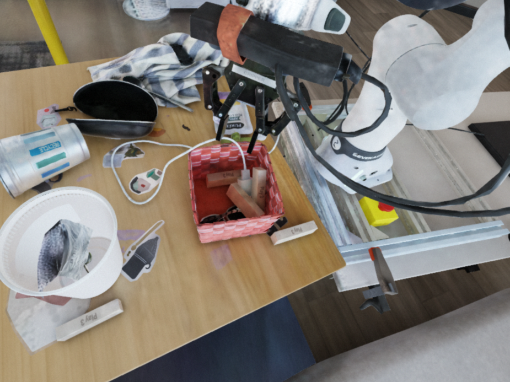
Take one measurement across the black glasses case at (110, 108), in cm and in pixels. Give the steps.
Real size ≈ 16.2 cm
Edge pixels: (73, 104), (157, 114)
Size in the image = sqrt((157 - 73)^2 + (114 - 104)^2) = 85 px
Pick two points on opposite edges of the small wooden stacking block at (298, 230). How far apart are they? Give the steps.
Real size ≈ 7.9 cm
Edge pixels: (271, 239), (316, 225)
Size in the image = sqrt((316 - 271)^2 + (239 - 225)^2) = 47 px
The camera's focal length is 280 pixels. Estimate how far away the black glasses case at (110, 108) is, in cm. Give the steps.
Depth = focal length * real size / size in the image = 280 * 16.2 / 85 = 53.4 cm
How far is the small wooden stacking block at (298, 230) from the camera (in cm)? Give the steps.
Depth = focal length * real size / size in the image = 280 * 7.9 / 47 = 47.1 cm
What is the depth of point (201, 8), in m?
0.258
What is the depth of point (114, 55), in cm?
205.3
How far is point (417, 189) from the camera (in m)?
0.846
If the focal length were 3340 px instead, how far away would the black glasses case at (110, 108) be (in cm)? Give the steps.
Depth = focal length * real size / size in the image = 3340 * 16.2 / 85 = 636.6 cm
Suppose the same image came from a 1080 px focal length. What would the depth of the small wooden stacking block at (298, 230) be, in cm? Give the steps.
Depth = focal length * real size / size in the image = 1080 * 7.9 / 47 = 181.5 cm
